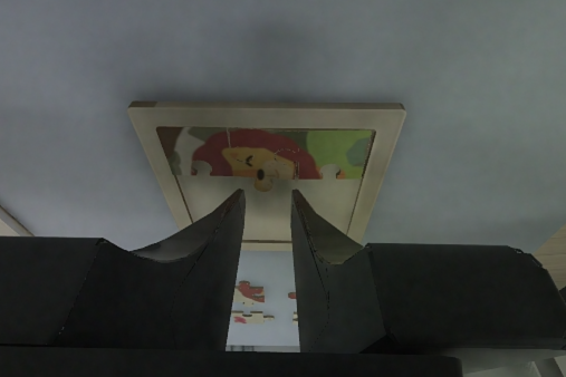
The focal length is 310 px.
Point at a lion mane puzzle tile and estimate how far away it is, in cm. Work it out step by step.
Location: (199, 147)
Edge pixels: (164, 151), (252, 151)
Span in the image = 252 - 164 = 88 px
True span: about 3.9 cm
Depth = focal length * true span / span in the image = 310 * 3.9 / 88 = 13.7 cm
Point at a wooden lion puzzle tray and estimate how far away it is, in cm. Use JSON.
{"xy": [188, 199], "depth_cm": 16.5}
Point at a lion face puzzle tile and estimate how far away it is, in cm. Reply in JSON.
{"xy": [265, 158], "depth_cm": 13.8}
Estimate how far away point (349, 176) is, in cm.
14.5
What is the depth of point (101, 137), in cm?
13.9
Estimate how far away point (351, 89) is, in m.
0.118
